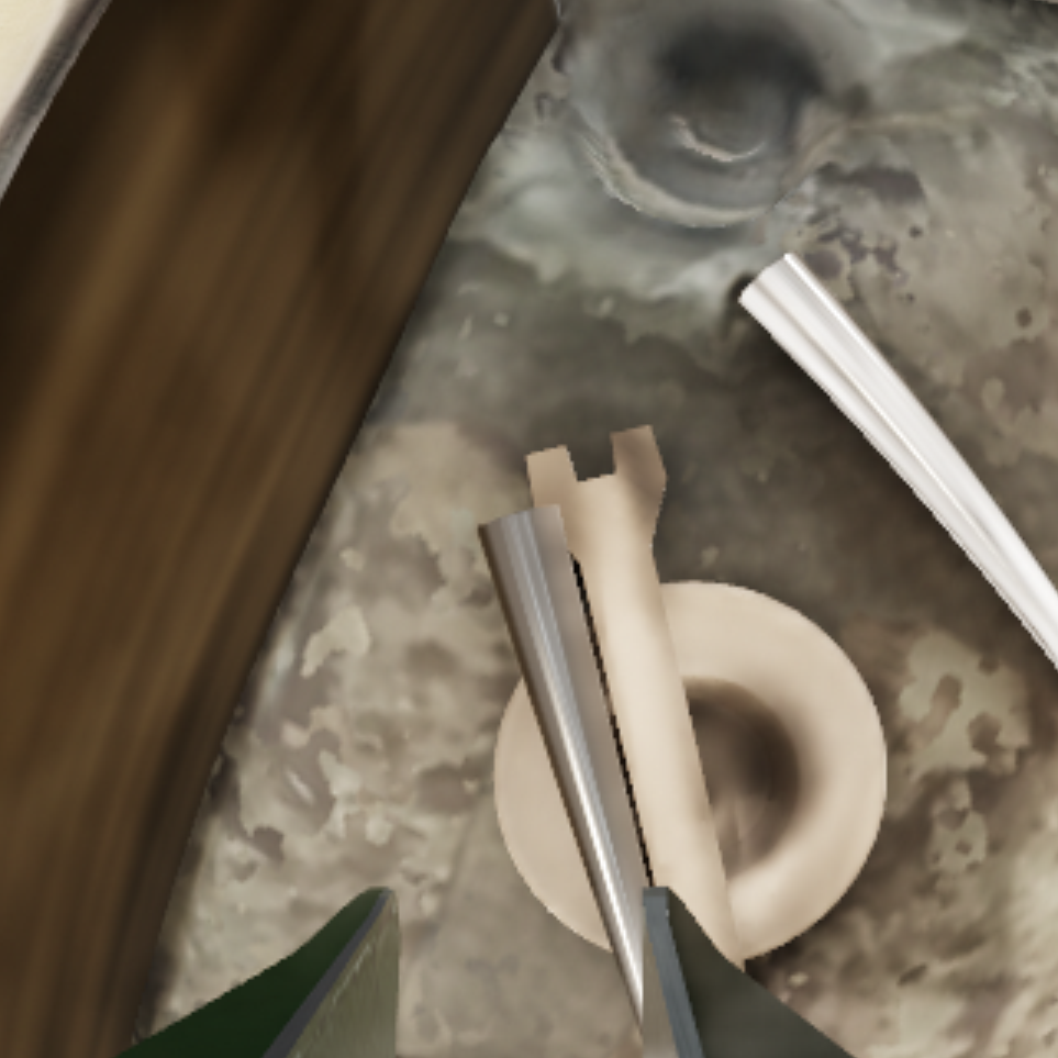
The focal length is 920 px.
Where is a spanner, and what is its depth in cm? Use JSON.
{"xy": [650, 700], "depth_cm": 23.0}
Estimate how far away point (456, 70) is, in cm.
19.3
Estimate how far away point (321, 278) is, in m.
0.186
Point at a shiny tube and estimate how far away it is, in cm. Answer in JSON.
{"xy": [598, 786], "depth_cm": 22.0}
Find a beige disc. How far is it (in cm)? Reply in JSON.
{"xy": [809, 723], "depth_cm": 23.0}
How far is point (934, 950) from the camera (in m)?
0.243
